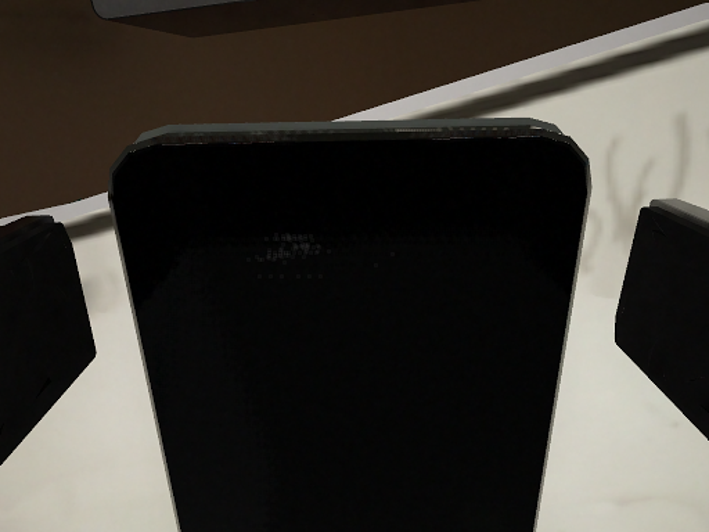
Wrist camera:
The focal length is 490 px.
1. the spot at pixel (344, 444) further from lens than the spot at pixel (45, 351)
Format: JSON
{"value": true}
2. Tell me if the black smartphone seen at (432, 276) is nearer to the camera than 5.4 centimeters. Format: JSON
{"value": false}
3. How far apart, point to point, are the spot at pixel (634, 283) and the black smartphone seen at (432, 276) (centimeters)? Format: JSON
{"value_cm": 3.1}
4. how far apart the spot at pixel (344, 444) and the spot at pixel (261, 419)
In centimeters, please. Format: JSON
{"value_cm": 1.6}
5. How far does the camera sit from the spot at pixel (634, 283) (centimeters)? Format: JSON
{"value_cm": 7.6}
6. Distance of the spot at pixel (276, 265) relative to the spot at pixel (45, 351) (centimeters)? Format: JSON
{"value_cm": 3.5}
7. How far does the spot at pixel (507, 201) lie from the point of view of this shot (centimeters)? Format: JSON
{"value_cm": 7.5}
